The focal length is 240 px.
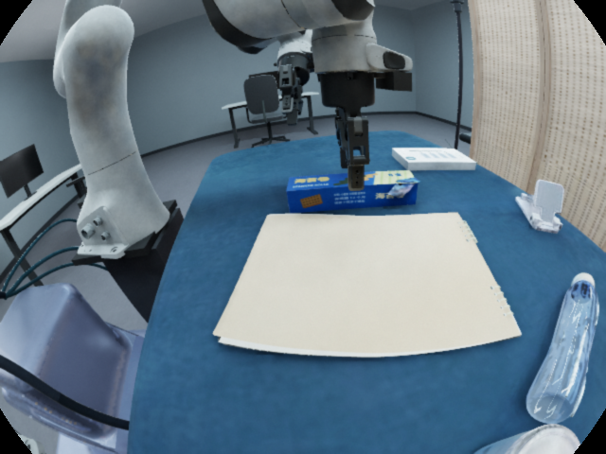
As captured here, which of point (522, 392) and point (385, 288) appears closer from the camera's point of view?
point (522, 392)

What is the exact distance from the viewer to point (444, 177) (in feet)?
1.485

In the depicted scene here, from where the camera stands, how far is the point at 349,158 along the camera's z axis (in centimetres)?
28.2

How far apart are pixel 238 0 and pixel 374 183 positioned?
30.7 cm

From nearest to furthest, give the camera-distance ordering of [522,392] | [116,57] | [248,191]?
[522,392] → [116,57] → [248,191]

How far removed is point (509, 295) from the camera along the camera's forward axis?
0.194 meters

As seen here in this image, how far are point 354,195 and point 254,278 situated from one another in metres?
0.198

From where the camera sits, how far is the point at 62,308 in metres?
0.217

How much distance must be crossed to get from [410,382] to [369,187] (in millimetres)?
275

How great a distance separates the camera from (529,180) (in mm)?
737

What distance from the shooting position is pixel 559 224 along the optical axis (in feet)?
0.796

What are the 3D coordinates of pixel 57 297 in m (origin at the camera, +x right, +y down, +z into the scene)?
(-0.365, 0.105, 0.218)

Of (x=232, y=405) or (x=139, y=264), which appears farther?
(x=139, y=264)

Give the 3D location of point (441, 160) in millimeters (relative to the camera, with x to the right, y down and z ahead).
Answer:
(318, -153, 482)

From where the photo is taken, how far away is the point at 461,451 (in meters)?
0.092

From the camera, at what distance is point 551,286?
0.600 feet

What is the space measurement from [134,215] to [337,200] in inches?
13.13

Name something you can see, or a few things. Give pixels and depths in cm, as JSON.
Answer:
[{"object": "slim blue cookie box", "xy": [322, 194], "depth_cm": 36.6}, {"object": "black tripod", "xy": [456, 8], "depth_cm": 62.0}, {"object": "white box", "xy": [415, 159], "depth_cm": 49.3}, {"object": "white phone stand", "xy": [545, 190], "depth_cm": 26.7}, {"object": "clear plastic bottle", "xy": [566, 301], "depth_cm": 13.3}, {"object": "flat beige stationery", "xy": [443, 284], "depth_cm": 22.5}]
